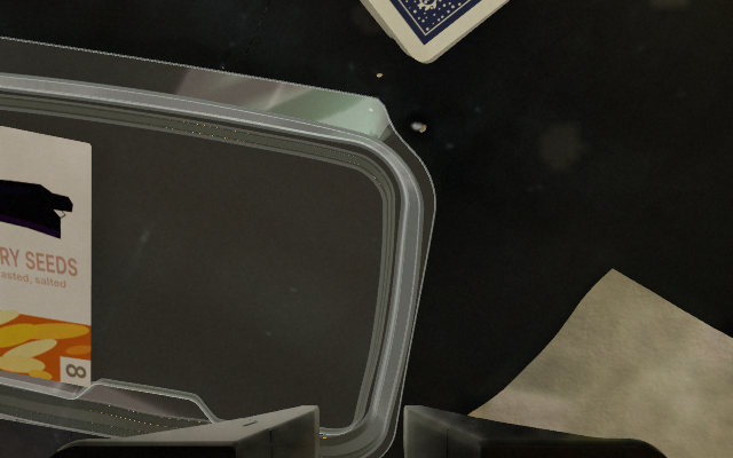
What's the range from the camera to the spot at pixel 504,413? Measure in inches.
9.2 inches
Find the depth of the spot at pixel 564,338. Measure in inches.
8.6 inches
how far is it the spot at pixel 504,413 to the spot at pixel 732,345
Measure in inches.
2.8 inches
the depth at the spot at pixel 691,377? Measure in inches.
8.7 inches
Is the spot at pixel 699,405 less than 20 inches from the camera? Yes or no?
Yes
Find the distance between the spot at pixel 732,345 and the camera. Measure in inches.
8.4 inches
